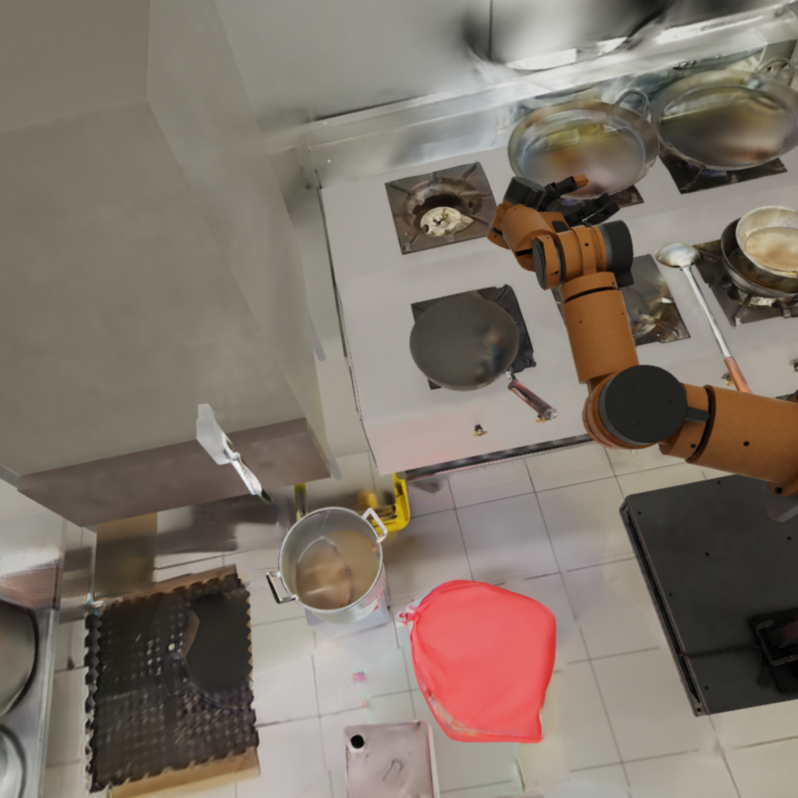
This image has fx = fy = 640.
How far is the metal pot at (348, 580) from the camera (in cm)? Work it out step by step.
Actual size: about 32.5 cm
Opposite edges: (324, 620), (328, 507)
Apparent size = sqrt((328 - 324)^2 + (620 - 507)^2) = 113 px
Depth = focal length * actual size / apparent size = 640 * 32.5 / 113 = 184.1 cm
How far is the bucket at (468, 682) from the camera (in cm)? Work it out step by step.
Actual size: about 38.2 cm
Opposite edges: (412, 660), (554, 662)
Apparent size = sqrt((554 - 412)^2 + (662 - 660)^2) = 142 px
Depth = focal length * actual size / apparent size = 640 * 38.2 / 142 = 172.2 cm
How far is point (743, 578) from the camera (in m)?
1.76
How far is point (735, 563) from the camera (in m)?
1.78
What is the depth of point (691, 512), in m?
1.86
